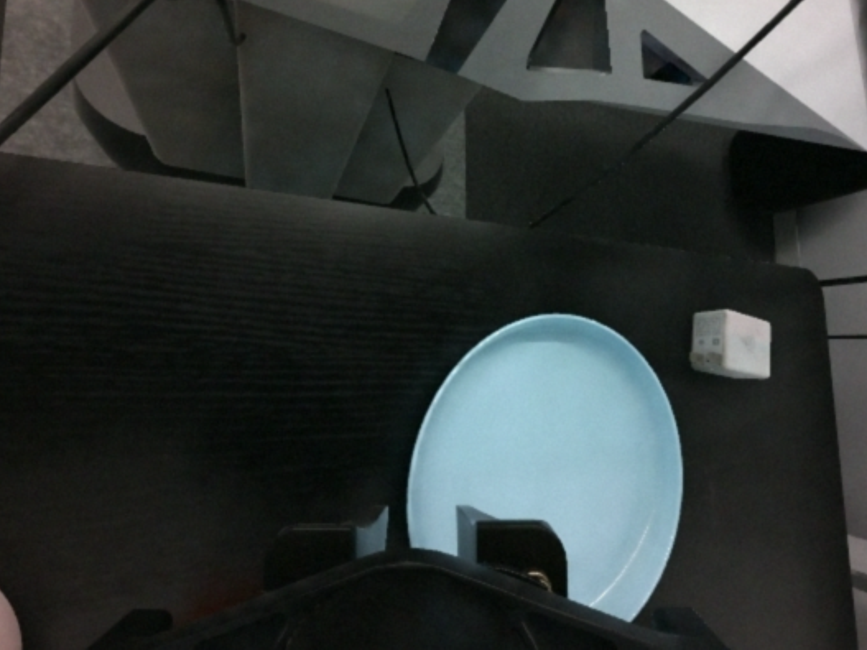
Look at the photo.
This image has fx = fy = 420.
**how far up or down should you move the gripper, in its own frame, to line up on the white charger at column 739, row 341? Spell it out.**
up: eighty-six millimetres

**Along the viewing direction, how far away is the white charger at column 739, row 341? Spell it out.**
two hundred ninety-two millimetres

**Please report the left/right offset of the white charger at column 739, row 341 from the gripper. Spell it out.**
right: two hundred thirteen millimetres

